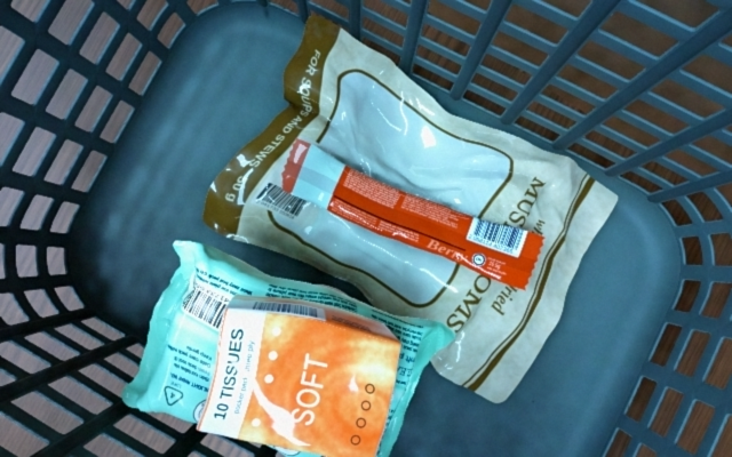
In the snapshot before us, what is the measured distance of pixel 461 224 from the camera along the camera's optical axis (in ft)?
0.97

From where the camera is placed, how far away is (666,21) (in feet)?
0.61

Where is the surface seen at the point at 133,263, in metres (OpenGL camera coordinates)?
(-0.152, -0.023, -0.334)

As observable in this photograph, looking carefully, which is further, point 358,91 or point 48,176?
point 48,176

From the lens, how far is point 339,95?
315 millimetres

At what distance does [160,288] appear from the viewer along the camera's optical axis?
33.3 cm

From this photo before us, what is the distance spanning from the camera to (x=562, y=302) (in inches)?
12.67

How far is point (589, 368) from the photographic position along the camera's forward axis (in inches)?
12.80

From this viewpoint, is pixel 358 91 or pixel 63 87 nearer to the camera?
pixel 358 91

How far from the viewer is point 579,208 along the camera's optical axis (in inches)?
12.80

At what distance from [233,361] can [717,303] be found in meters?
0.33

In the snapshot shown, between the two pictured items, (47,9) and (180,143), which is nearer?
(47,9)

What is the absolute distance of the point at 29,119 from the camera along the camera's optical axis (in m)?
0.26

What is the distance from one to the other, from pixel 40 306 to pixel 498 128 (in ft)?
1.11

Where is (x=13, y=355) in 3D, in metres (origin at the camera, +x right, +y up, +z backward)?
(-0.247, -0.089, -0.358)

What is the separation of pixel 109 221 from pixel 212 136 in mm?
87

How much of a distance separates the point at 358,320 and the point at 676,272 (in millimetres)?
223
